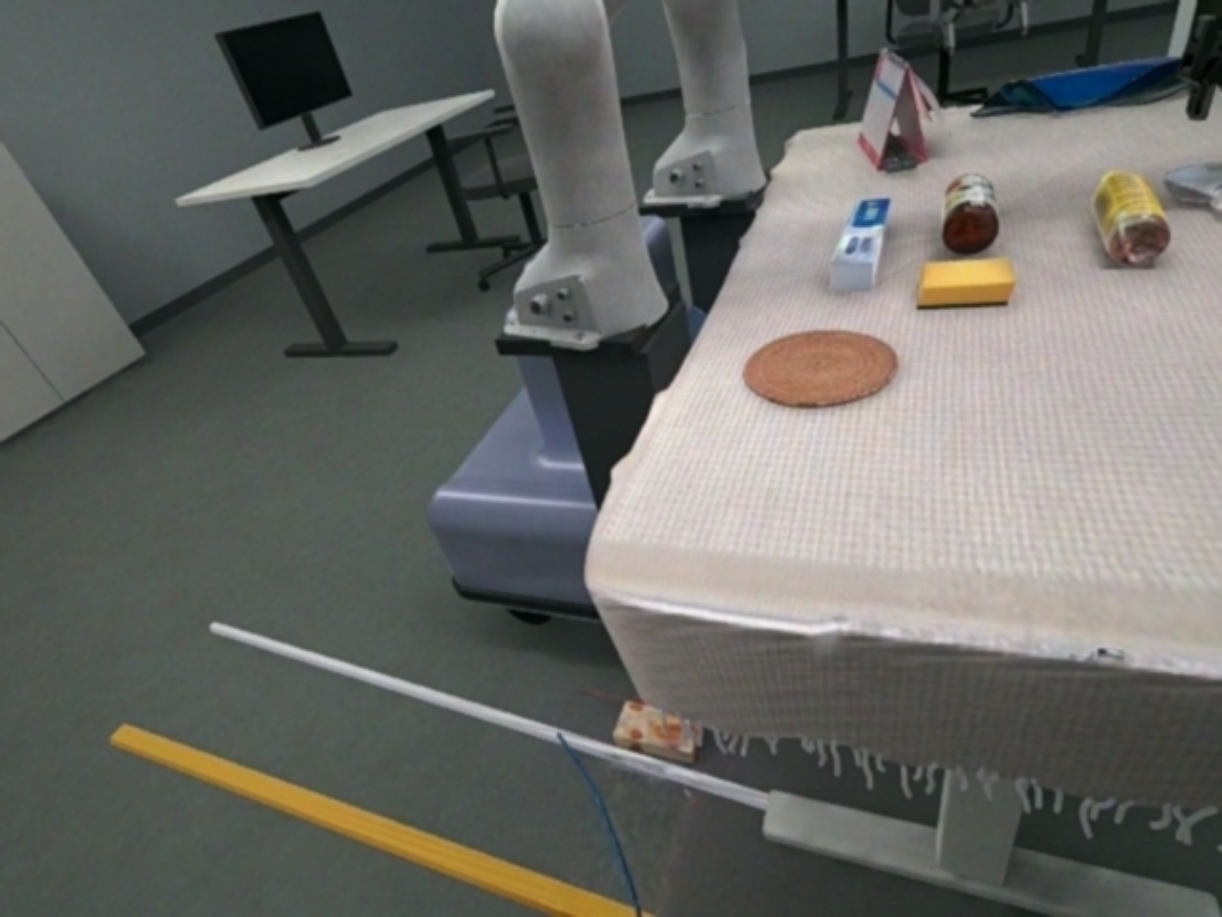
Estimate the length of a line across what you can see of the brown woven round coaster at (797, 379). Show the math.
Real span ≈ 15.5 cm
Edge pixels: (743, 369), (896, 369)
Span in the image = 896 - 743 = 153 px
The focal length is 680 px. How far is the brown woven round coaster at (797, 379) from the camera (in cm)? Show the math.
Depth = focal length * real span / span in the image = 680 * 15.5 / 153 = 68.9 cm
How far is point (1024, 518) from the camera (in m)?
0.504
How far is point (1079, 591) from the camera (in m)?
0.446
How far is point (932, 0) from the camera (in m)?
1.018
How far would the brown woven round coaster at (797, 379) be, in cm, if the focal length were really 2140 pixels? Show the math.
Depth = focal length * real span / span in the image = 2140 * 15.5 / 153 = 216.8 cm
